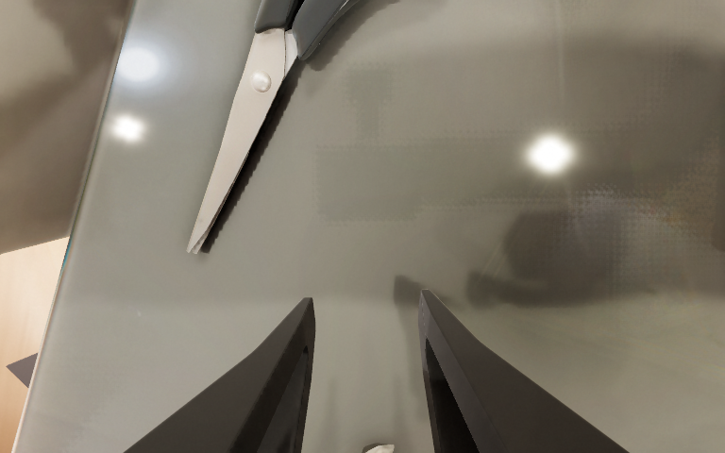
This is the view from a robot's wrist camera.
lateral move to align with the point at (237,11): Left by 2.1 inches.
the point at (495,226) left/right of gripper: Right.
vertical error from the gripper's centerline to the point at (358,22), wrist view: Up by 3.1 inches.
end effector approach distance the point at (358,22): 3.3 inches.
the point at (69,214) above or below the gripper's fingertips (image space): Above.
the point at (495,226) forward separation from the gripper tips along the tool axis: 2.7 inches.
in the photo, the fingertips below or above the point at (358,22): Below.
